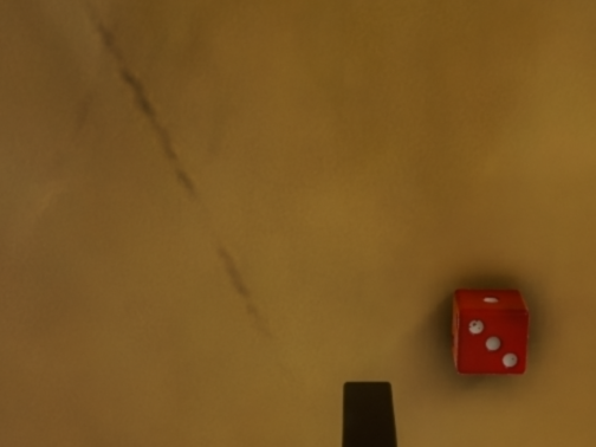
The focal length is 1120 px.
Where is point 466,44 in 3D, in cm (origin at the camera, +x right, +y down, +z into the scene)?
(3.4, -3.5, 22.4)

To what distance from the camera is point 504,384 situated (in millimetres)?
244

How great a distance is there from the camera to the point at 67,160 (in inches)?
9.23

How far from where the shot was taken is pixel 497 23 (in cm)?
22.3

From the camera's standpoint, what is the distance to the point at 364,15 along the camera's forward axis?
0.734 ft

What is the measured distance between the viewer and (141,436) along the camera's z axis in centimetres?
25.1

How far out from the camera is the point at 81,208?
9.34 inches

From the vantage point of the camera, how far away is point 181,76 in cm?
22.9

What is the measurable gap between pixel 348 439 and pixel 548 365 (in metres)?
0.110

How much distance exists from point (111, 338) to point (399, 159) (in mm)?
73

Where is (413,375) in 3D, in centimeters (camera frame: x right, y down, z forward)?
(2.5, 3.3, 24.4)

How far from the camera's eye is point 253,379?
0.246 meters

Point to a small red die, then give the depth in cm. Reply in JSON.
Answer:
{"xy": [492, 319], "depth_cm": 22.4}
